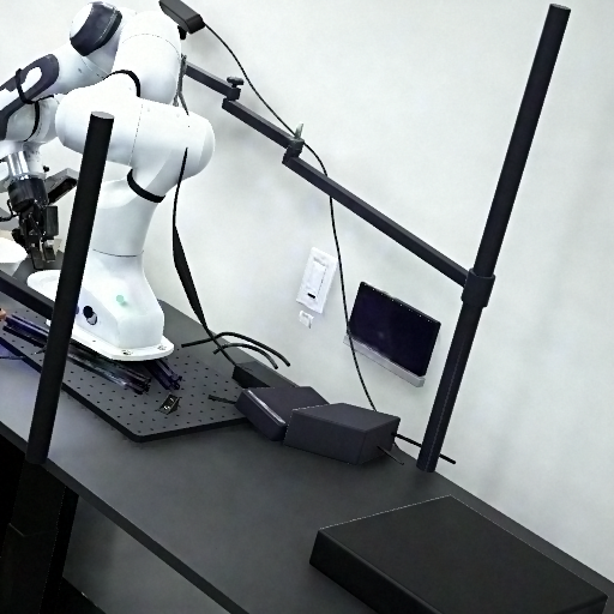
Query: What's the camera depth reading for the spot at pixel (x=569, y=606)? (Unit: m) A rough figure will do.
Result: Approx. 2.1 m.
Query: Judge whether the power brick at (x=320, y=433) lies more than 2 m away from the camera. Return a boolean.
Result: True
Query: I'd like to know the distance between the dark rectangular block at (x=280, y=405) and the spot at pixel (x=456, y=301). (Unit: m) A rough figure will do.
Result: Approx. 0.4 m.
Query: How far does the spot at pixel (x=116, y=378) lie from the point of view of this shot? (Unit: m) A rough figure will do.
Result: Approx. 2.5 m.
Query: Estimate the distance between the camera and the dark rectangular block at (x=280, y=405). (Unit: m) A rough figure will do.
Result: Approx. 2.6 m.
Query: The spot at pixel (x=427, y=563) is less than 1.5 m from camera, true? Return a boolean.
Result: False
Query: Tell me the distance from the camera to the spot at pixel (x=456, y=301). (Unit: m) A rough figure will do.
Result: Approx. 2.7 m.
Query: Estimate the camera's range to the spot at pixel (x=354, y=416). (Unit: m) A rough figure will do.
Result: Approx. 2.5 m.
